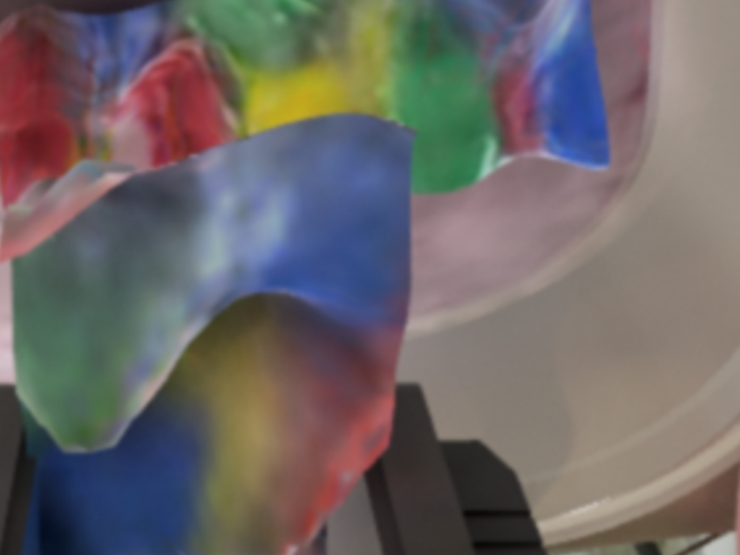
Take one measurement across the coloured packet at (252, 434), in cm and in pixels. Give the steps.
Physical size: about 2.8 cm
Opposite edges: (37, 458), (391, 419)
Apparent size = sqrt((391 - 37)^2 + (458 - 419)^2) = 356 px
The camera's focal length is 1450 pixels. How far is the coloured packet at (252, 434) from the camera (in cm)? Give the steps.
Distance = focal length * physical size / apparent size = 1450 * 2.8 / 356 = 11.4 cm
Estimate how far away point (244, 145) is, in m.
0.097
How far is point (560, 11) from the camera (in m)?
0.156
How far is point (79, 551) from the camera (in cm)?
11.4
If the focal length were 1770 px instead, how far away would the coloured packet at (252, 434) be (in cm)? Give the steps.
Distance = focal length * physical size / apparent size = 1770 * 2.8 / 356 = 13.9 cm
